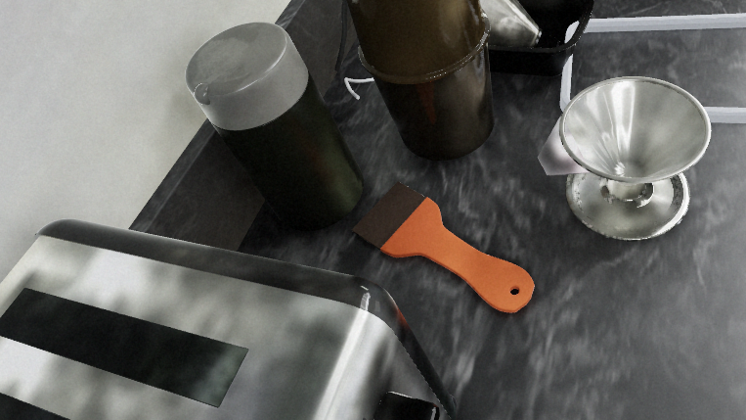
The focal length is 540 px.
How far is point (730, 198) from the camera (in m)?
0.44
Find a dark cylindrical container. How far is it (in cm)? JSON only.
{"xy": [314, 193], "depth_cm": 47.1}
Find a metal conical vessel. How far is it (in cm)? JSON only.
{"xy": [618, 119], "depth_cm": 44.3}
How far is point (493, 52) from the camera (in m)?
0.56
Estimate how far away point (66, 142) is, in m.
0.36
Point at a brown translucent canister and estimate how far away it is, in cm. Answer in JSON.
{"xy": [433, 121], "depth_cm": 48.1}
